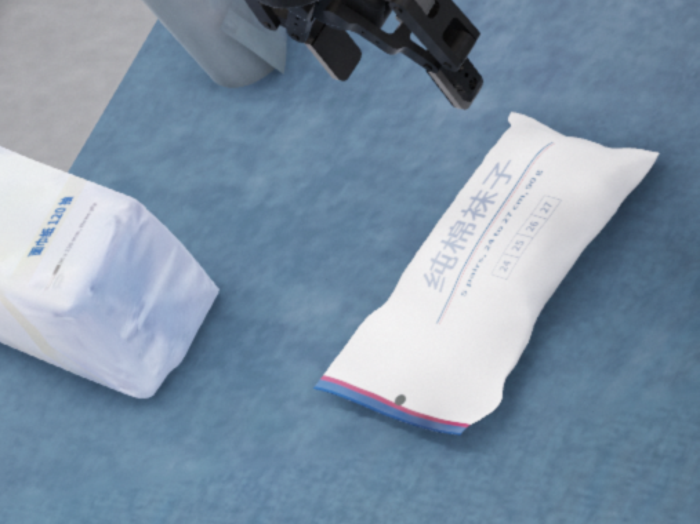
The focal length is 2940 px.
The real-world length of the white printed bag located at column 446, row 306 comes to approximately 0.20 metres.
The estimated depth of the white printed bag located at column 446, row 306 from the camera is 1.70 metres.
